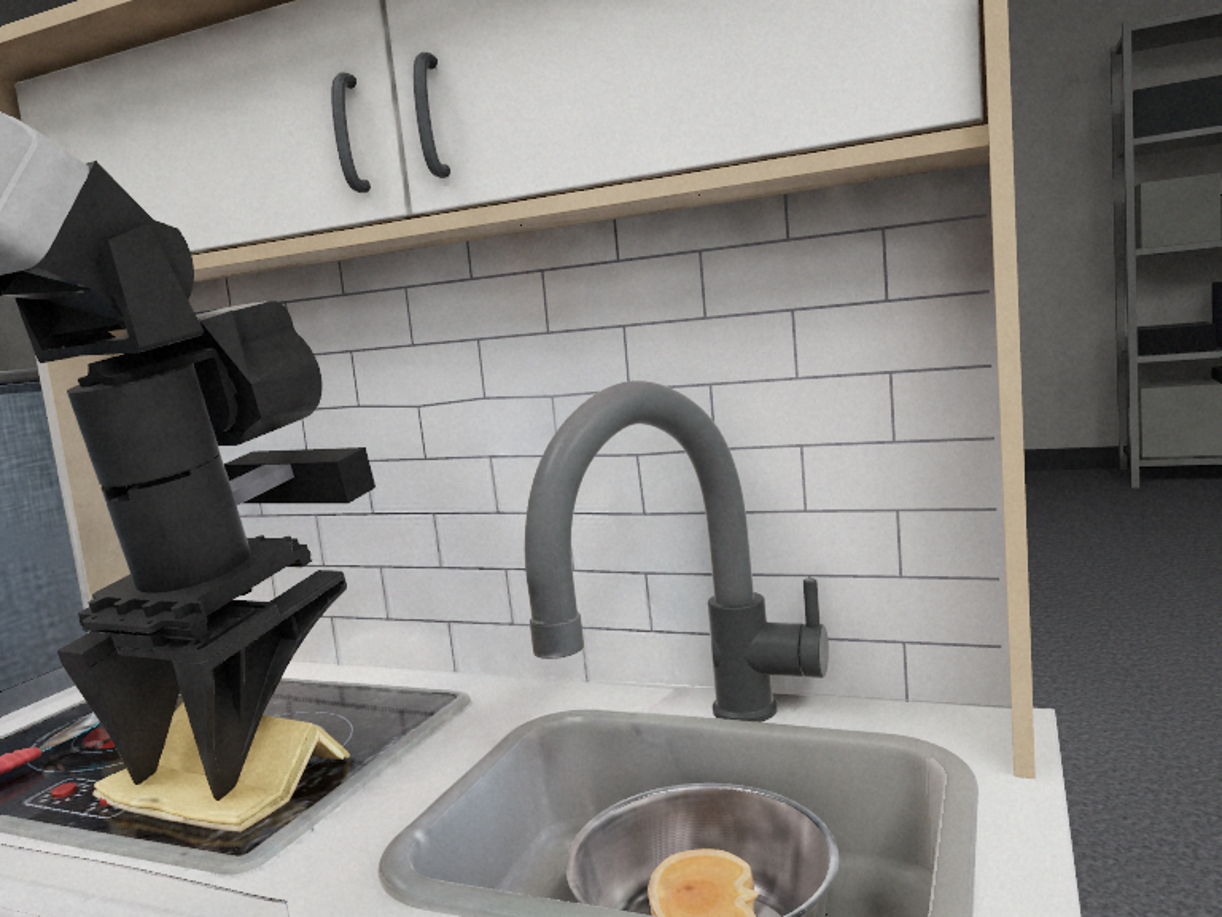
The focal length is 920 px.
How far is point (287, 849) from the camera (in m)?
0.43
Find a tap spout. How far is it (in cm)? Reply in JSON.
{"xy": [718, 487], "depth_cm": 49.4}
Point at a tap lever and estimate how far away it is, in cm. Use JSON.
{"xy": [809, 658], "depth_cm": 48.9}
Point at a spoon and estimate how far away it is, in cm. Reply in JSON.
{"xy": [7, 763], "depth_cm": 51.8}
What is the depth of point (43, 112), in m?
0.60
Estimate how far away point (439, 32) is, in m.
0.49
